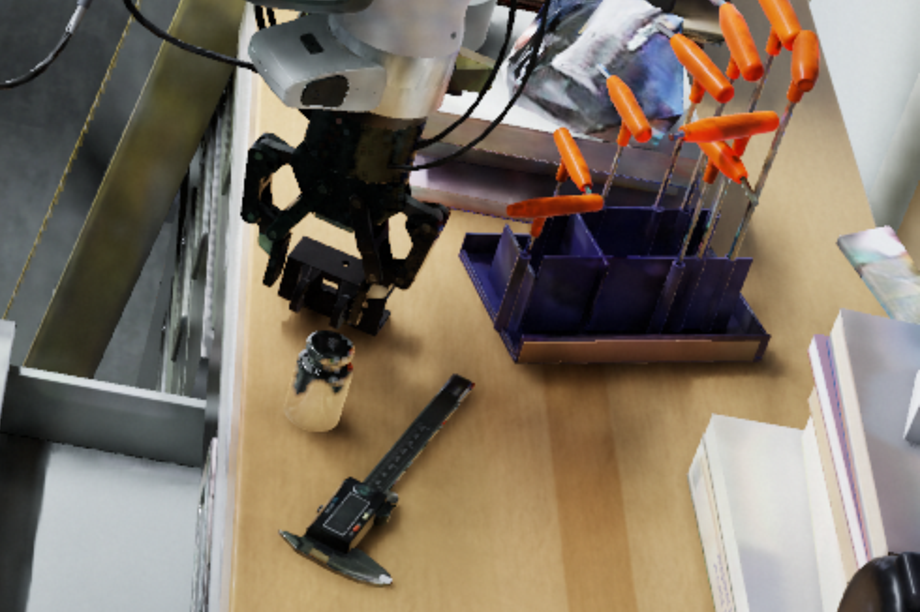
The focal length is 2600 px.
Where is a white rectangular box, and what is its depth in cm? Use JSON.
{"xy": [759, 492], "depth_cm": 166.4}
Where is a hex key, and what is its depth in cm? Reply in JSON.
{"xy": [746, 57], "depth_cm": 181.1}
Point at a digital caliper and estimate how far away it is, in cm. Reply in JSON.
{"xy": [316, 545], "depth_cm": 161.0}
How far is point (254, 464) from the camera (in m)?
1.668
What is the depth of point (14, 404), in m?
1.996
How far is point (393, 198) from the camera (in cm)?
171.9
